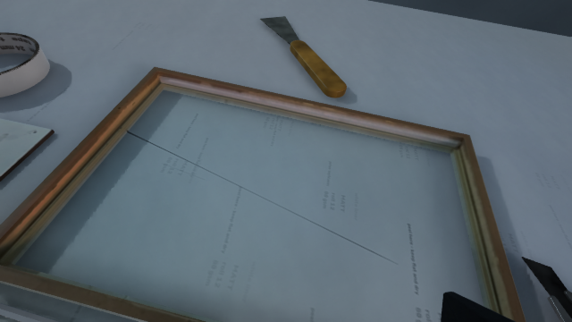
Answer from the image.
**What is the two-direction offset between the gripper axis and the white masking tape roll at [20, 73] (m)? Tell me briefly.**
Go 0.242m left and 0.078m up.

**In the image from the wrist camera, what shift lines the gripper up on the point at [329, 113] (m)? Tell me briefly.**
Just 0.047m right and 0.041m up.

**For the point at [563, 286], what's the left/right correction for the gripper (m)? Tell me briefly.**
Close to 0.186m right.

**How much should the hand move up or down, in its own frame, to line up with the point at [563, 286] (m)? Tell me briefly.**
It's 0.057m down in the gripper's frame.

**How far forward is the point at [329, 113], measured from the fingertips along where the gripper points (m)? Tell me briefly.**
Roughly 0.207m ahead of the tips.

